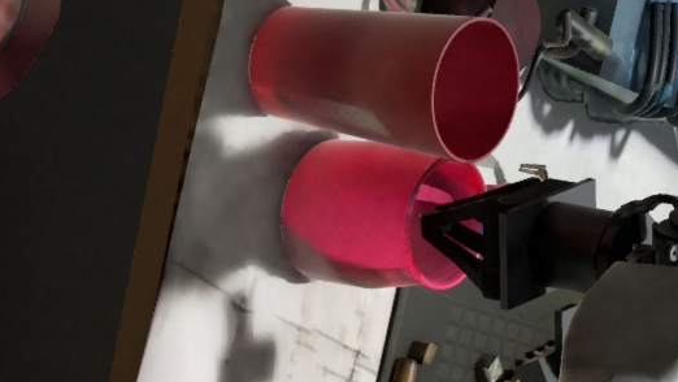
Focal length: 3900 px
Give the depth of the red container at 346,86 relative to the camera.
Depth: 2.55 meters.

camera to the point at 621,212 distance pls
Roughly 2.51 meters.

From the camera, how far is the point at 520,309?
2.90 meters, roughly.

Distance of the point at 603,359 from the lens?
Depth: 2.36 meters.

